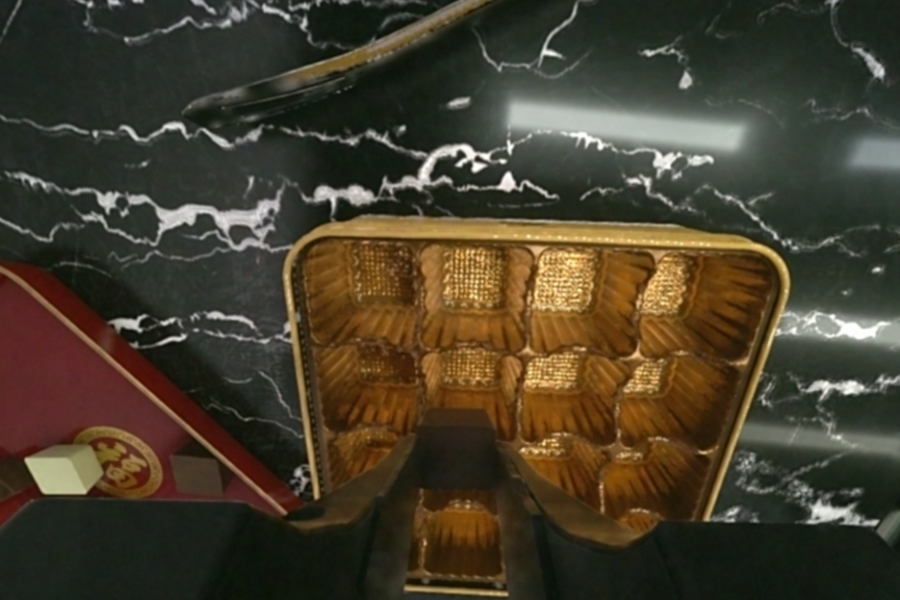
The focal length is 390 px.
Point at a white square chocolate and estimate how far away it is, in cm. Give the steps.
Pixel: (79, 464)
Edges: (64, 445), (64, 493)
Size in pixels = 493 − 445 = 48 px
True size ≈ 2.9 cm
Distance = focal length × true size / size in pixels = 390 × 2.9 / 48 = 23.6 cm
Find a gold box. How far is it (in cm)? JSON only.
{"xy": [511, 232], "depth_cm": 13.6}
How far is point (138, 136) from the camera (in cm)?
18.1
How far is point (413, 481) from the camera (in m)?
0.127
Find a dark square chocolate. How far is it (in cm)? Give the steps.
Pixel: (451, 439)
Edges: (456, 407), (456, 489)
Size in pixels = 489 − 407 = 82 px
True size ≈ 3.0 cm
Distance = focal length × true size / size in pixels = 390 × 3.0 / 82 = 14.3 cm
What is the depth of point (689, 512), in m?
0.185
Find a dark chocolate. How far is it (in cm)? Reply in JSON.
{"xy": [9, 475], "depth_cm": 24.5}
